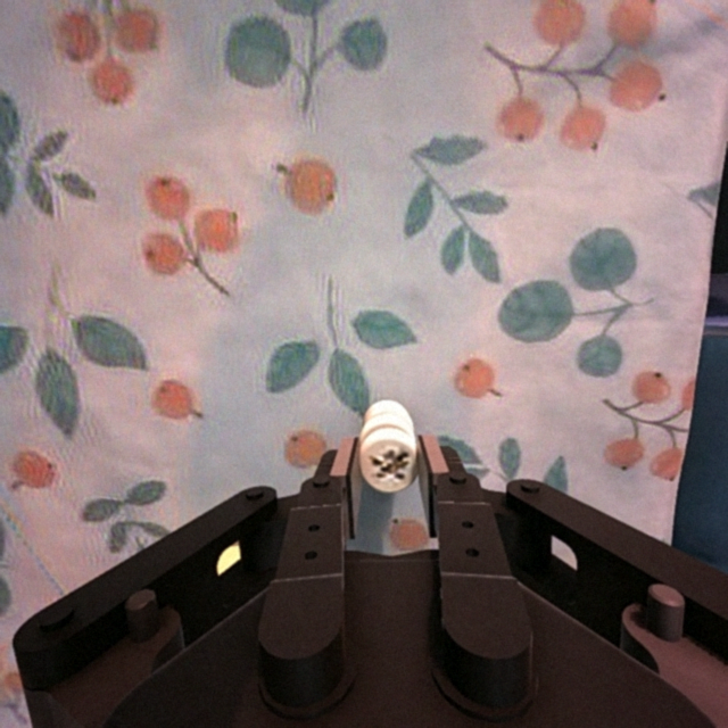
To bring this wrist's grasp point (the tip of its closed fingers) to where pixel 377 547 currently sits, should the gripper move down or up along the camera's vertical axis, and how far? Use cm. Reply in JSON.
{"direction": "down", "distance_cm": 6.5}

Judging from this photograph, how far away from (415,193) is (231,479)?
0.18 m

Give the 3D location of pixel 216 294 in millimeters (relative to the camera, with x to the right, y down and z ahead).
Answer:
(-76, -36, 201)

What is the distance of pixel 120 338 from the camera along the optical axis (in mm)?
208

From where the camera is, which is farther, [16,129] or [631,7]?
[16,129]

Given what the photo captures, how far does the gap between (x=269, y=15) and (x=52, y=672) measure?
0.24m

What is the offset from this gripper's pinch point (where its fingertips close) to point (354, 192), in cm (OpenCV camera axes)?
(-1.5, -12.3, 3.8)

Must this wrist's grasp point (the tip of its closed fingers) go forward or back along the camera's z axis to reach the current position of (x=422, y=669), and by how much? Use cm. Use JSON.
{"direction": "back", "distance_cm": 9.4}

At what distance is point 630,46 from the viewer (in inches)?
6.73

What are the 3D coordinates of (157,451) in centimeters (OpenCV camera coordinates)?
(-11.6, 4.9, 21.8)

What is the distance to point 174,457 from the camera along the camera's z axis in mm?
219

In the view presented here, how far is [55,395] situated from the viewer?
21.5cm

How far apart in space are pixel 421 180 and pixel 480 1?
77 millimetres

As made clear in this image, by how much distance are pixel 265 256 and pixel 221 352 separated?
56 millimetres

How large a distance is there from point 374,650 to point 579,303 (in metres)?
0.18

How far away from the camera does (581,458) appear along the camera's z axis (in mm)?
205

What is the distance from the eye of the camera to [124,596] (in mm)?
73

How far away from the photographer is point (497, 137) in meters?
0.18

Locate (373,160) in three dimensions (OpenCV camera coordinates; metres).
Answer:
(0.005, -0.097, 0.186)

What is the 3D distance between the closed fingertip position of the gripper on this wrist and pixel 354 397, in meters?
0.06

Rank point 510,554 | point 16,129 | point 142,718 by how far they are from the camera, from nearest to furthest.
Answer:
point 142,718
point 510,554
point 16,129

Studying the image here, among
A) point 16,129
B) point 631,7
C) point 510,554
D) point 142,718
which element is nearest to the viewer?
point 142,718

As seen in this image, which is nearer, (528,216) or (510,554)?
(510,554)

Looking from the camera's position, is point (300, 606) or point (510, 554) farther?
point (510, 554)

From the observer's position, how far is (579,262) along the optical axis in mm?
187

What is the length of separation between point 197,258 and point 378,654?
0.19m

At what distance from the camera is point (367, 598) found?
0.07m
